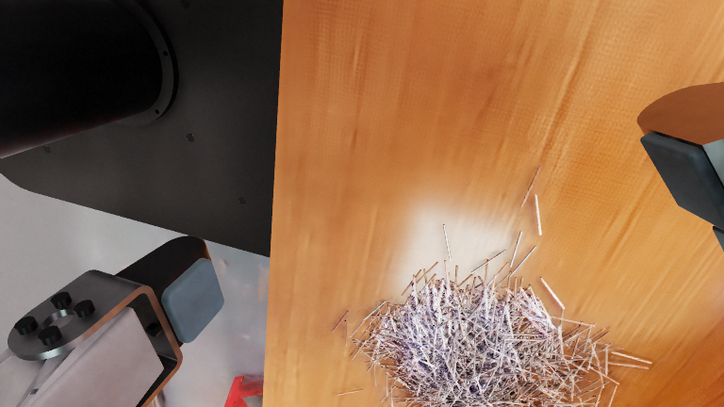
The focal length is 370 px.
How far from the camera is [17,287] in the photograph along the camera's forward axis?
149.1 cm

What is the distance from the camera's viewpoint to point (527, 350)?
18.0 centimetres

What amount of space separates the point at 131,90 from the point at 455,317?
0.496 m

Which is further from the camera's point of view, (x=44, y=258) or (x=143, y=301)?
(x=44, y=258)

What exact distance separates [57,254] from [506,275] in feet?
5.515

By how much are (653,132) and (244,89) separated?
0.520 metres

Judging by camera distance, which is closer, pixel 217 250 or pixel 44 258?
pixel 217 250

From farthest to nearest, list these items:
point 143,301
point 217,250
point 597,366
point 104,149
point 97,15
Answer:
1. point 217,250
2. point 104,149
3. point 97,15
4. point 597,366
5. point 143,301

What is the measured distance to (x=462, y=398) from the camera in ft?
0.640

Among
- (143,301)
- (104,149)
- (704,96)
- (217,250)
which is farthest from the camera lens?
(217,250)

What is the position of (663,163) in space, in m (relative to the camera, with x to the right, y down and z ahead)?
(0.067, -0.009, 0.082)

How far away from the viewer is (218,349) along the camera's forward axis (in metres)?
1.426

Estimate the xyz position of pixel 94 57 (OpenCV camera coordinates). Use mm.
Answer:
(-301, -164, 418)

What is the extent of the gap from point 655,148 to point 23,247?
1.856m

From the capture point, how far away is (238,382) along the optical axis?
4.748 ft

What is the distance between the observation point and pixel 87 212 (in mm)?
1235

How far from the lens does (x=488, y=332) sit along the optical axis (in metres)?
0.179

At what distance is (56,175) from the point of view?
0.662 meters

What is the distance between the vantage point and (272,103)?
526mm

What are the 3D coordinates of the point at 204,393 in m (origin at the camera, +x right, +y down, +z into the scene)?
(-0.671, 0.807, 1.576)

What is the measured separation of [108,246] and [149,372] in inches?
56.83

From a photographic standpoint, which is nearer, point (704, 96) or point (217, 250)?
point (704, 96)

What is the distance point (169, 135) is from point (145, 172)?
0.303ft
